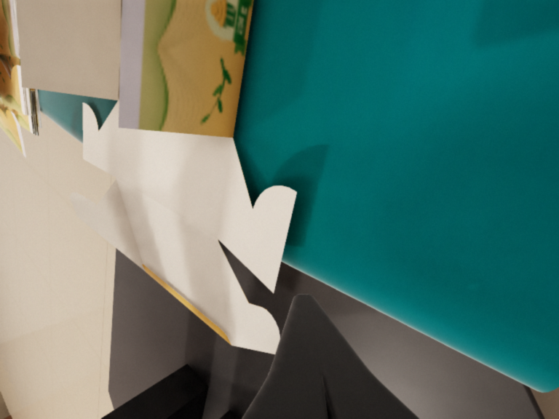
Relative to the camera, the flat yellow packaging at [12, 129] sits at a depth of 42.7 cm.
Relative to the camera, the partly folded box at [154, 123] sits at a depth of 14.5 cm.
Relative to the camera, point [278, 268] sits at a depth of 15.2 cm.
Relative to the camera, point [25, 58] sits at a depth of 20.1 cm.
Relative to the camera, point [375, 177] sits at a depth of 13.4 cm.
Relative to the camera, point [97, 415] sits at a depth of 147.3 cm.
